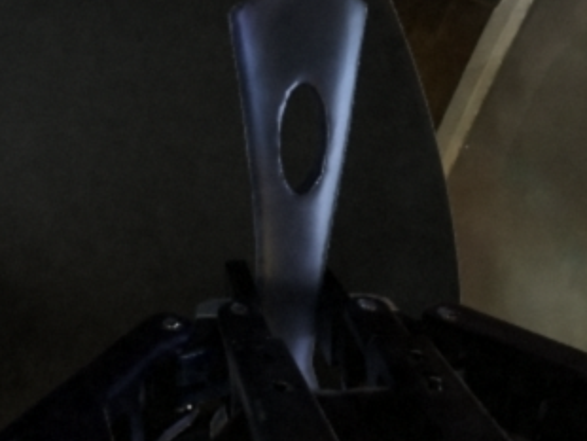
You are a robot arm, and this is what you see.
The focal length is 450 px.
(1) Give me the depth of point (258,320). (Unit: centimetres)
Solution: 11.3 cm.
(2) Of point (521,415) and point (214,205), which is a longer way from the camera?
Solution: Point (214,205).
(3) Say the depth of point (258,388). (Unit: centimetres)
Solution: 8.2 cm.
(4) Between point (542,173) and point (258,320), how far is it in centimetres?
Solution: 76.4 cm.
(5) Point (542,173) is less than 37 cm from camera, true?
Solution: No.
